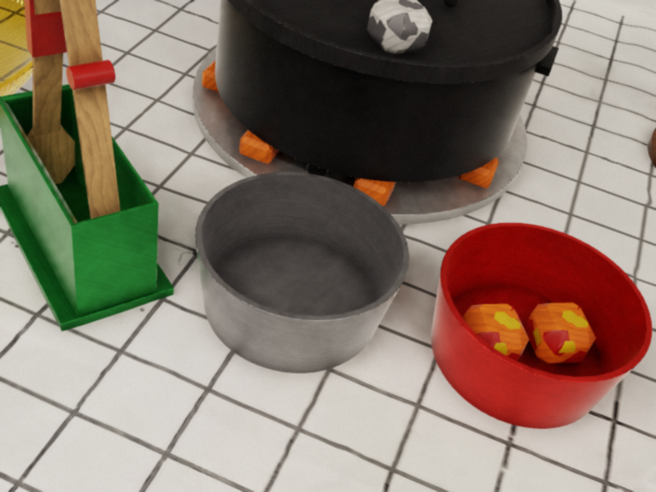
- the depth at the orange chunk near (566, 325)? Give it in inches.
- 16.5 in
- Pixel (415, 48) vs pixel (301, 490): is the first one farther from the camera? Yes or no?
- yes
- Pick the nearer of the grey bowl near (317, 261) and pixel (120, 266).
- pixel (120, 266)
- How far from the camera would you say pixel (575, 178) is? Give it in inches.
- 22.5 in
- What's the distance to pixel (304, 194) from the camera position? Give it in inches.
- 17.9 in
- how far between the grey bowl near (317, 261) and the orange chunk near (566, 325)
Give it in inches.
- 5.4 in
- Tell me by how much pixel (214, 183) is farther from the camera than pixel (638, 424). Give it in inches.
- 3.4 in
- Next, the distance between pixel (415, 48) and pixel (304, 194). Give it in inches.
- 4.0 in
